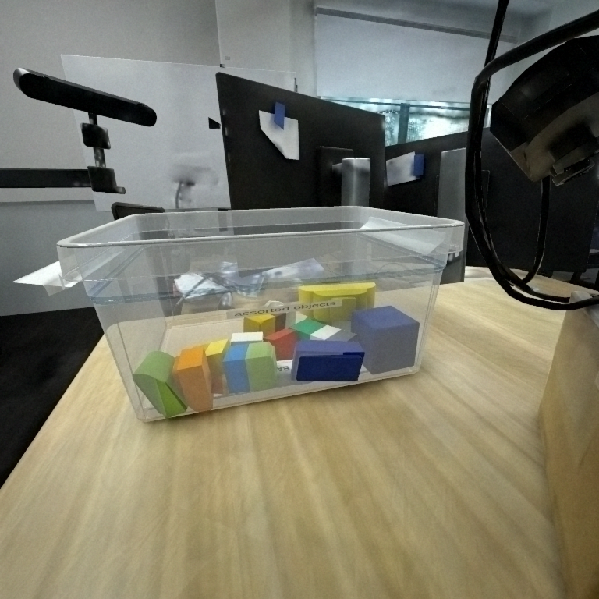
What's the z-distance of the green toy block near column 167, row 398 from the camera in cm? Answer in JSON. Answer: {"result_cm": 25.0}
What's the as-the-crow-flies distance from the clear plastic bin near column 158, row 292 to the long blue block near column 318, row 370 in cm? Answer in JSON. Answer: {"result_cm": 14.7}
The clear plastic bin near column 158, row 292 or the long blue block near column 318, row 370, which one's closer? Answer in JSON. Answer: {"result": "clear plastic bin"}
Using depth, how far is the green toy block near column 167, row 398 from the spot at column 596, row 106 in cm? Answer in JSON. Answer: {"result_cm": 29.7}
